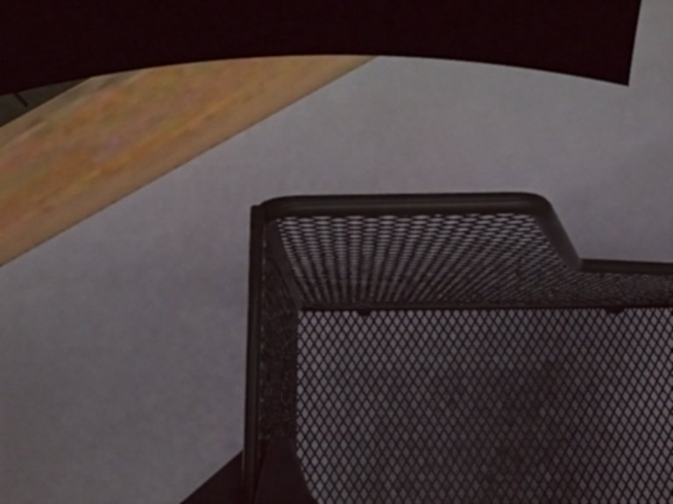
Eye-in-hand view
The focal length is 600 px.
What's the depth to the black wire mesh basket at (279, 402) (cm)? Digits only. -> 15.6
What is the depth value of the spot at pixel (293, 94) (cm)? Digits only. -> 35.7
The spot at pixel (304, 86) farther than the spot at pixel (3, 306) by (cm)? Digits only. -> 5.0
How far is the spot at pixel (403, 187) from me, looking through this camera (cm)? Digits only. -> 31.7
